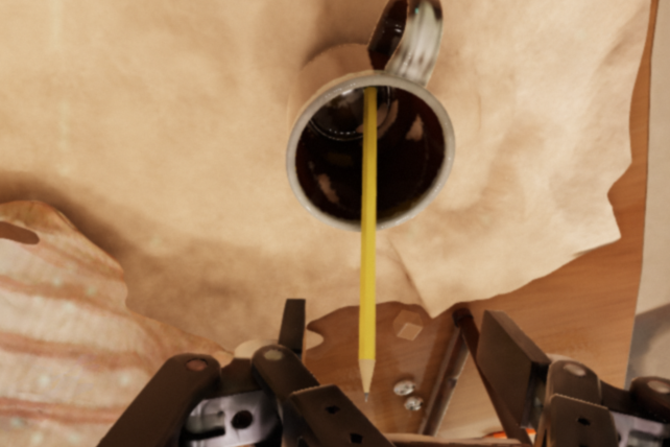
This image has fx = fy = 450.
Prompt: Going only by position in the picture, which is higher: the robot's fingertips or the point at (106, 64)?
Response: The point at (106, 64) is higher in the picture.

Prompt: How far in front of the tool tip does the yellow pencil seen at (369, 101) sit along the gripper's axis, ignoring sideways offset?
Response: That'd be 9.5 cm.

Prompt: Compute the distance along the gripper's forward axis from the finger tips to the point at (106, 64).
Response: 11.5 cm in the pointing direction.

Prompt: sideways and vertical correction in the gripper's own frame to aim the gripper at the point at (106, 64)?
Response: In the gripper's frame, pointing the fingers straight at the point at (106, 64) calls for a shift of 14.2 cm to the left and 10.2 cm up.

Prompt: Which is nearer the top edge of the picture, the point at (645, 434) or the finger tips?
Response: The finger tips are nearer the top of the picture than the point at (645, 434).

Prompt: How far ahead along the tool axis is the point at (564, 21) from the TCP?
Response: Around 11.9 cm forward.

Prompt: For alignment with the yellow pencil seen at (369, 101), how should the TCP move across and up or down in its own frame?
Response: To line the gripper up with the yellow pencil seen at (369, 101) in its own frame, it should move 0.2 cm to the right and 8.2 cm up.

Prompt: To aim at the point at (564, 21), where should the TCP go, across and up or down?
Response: Jog 11.3 cm to the right and 12.6 cm up.

